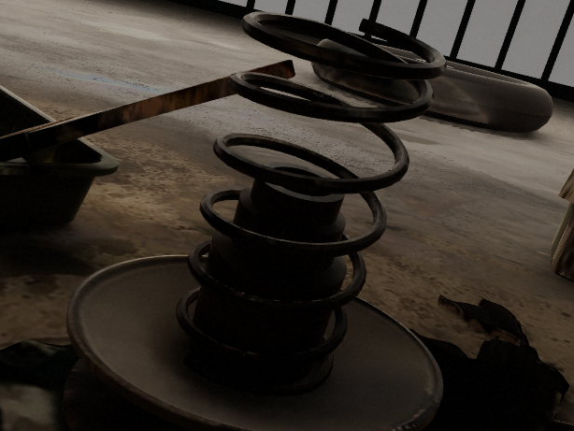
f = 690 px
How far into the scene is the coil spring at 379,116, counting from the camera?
The depth is 6.8 inches.
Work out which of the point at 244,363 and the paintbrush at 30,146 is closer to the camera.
The point at 244,363 is closer.
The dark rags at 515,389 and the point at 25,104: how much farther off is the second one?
Estimated 5.9 inches.
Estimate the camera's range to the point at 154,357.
Approximately 8.2 inches.
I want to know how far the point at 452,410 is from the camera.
Approximately 10.7 inches.
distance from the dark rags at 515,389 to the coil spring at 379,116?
It comes to 7.0 inches.
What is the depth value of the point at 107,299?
Somewhere near 9.0 inches.
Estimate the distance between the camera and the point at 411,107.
Approximately 7.1 inches.
